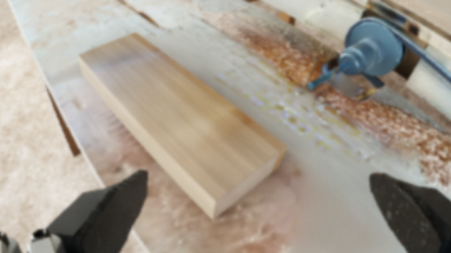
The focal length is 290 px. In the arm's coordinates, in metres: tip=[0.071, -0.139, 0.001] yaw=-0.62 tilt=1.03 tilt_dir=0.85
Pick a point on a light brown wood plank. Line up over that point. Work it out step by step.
Light brown wood plank: pixel (202, 133)
Spot straight below the gripper: (234, 246)
Gap right in the image ≈ -0.031 m
Gap up in the image ≈ 0.082 m
Image right, in the arm's axes = (cos(yaw), sin(yaw)) = (cos(-0.62), sin(-0.62)) = (0.814, -0.581)
Image up, in the arm's axes = (-sin(yaw), cos(yaw)) = (0.581, 0.814)
Move = gap right × image right + gap up × image up = -0.031 × (0.814, -0.581) + 0.082 × (0.581, 0.814) = (0.022, 0.085) m
Goal = tip + move = (0.071, -0.139) + (0.022, 0.085) = (0.093, -0.054) m
Distance to move = √(0.022² + 0.085²) = 0.088 m
Lined up to begin with (within 0.02 m)? 0.088 ≥ 0.02, so no
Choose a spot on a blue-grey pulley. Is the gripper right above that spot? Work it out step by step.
Blue-grey pulley: pixel (379, 54)
Spot straight below the gripper: (234, 246)
Gap right in the image ≈ 0.212 m
Gap up in the image ≈ 0.286 m
Image right, in the arm's axes = (cos(yaw), sin(yaw)) = (cos(-0.62), sin(-0.62)) = (0.814, -0.581)
Image up, in the arm's axes = (-sin(yaw), cos(yaw)) = (0.581, 0.814)
Move = gap right × image right + gap up × image up = 0.212 × (0.814, -0.581) + 0.286 × (0.581, 0.814) = (0.339, 0.110) m
Goal = tip + move = (0.071, -0.139) + (0.339, 0.110) = (0.410, -0.029) m
Distance to move = √(0.339² + 0.110²) = 0.356 m
Lined up (within 0.02 m)? 0.356 ≥ 0.02, so no
